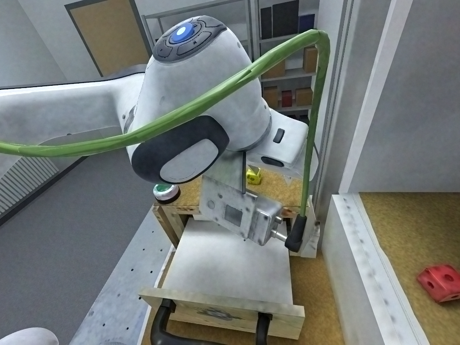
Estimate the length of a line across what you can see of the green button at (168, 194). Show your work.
Actual size ≈ 6.8 cm
Endpoints: (154, 194), (180, 194)
Size in the image = 180 − 154 = 26 px
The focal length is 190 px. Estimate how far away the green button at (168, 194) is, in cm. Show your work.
Depth = focal length × actual size ÷ size in the image = 190 × 6.8 ÷ 26 = 49.7 cm
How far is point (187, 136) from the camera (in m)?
0.188
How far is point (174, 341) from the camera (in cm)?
33.8
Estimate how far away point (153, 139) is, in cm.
18.6
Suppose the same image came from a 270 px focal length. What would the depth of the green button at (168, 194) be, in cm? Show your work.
Depth = focal length × actual size ÷ size in the image = 270 × 6.8 ÷ 26 = 70.6 cm
